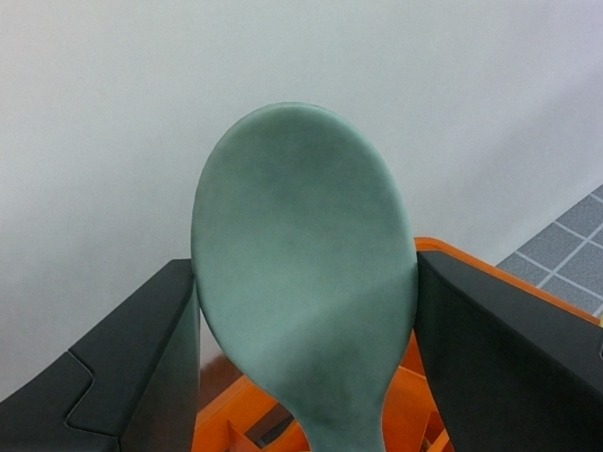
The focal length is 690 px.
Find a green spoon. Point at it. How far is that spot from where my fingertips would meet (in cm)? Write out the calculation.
Where the fingertips would meet: at (295, 285), depth ≈ 11.1 cm
Green spoon: at (296, 318), depth ≈ 11.0 cm
Ahead = object depth − fingertip depth = 11.0 − 11.1 = -0.1 cm
Right of the fingertips ≈ 0.0 cm
Down from the fingertips ≈ 0.5 cm
Distance = √(ahead² + right² + down²) = √((-0.1)² + 0.0² + 0.5²) = 0.5 cm
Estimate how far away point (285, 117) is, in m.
0.084
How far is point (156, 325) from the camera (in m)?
0.081
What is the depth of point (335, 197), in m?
0.100
